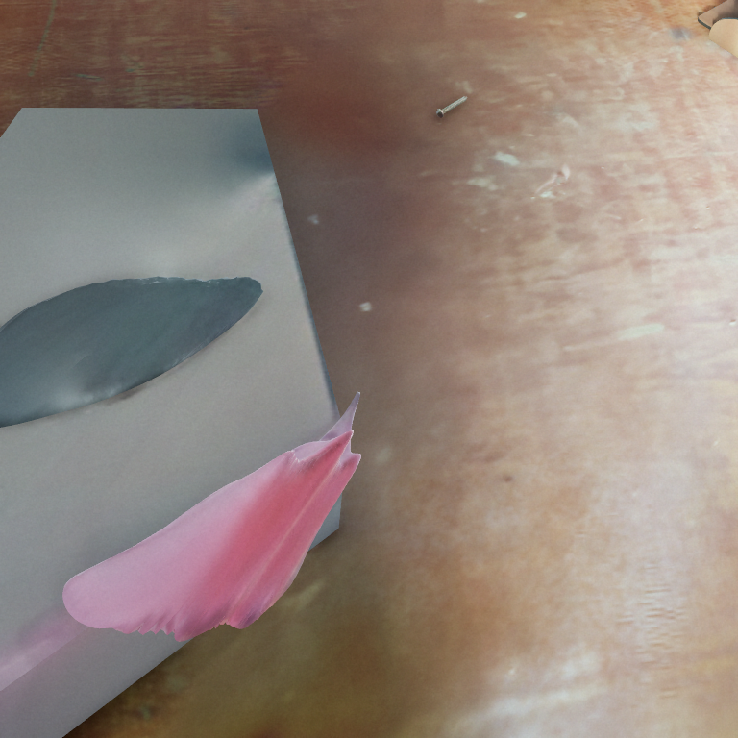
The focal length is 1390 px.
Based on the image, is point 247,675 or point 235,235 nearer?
point 247,675

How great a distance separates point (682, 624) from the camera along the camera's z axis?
86.7 centimetres

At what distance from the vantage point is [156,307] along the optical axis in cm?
86.6

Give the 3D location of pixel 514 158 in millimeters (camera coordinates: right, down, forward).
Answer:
(120, -174, 1149)

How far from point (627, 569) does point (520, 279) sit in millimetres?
262

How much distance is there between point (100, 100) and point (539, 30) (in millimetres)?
402

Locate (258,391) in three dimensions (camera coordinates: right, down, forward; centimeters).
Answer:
(-6.7, 1.4, 85.1)

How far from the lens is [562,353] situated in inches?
39.77

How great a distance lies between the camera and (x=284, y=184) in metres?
1.112

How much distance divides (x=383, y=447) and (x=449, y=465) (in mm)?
46

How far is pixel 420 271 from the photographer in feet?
3.465

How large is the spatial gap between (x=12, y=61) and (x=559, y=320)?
527 mm

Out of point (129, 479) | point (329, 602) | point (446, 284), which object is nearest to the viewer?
point (129, 479)

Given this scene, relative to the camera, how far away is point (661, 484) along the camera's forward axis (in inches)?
36.90

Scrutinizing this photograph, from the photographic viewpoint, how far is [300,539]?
2.601 ft

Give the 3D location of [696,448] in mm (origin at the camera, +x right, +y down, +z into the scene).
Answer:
(225, 55, 960)

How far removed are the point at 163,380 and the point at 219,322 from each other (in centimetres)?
5.4

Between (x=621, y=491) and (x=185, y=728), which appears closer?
(x=185, y=728)

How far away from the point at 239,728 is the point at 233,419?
7.09 inches

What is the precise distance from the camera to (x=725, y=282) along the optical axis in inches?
42.04

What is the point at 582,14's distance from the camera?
4.225 ft

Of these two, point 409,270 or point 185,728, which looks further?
point 409,270

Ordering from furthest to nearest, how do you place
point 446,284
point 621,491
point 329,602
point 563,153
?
point 563,153
point 446,284
point 621,491
point 329,602
